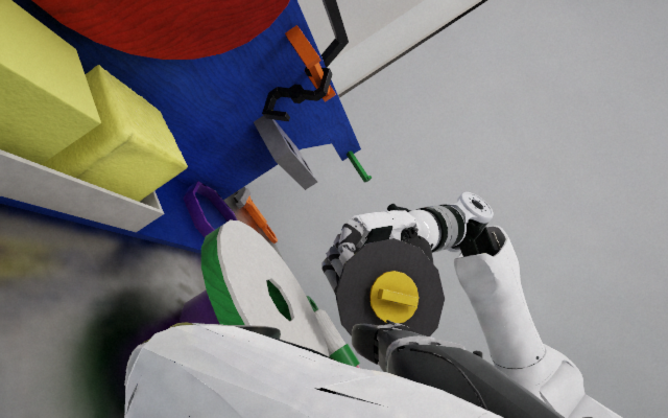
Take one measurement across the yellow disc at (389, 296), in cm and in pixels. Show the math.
True span ≈ 3.9 cm
Edge pixels: (369, 296), (418, 296)
Span in the image = 418 - 369 = 49 px
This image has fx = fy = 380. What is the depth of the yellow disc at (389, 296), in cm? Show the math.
Depth = focal length × true span / span in the image = 380 × 3.9 / 49 = 30.2 cm
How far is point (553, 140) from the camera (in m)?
0.962
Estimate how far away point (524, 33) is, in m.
1.054
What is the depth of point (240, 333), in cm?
8.5
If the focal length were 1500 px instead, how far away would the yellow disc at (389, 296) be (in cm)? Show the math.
Depth = focal length × true span / span in the image = 1500 × 3.9 / 49 = 119.4 cm
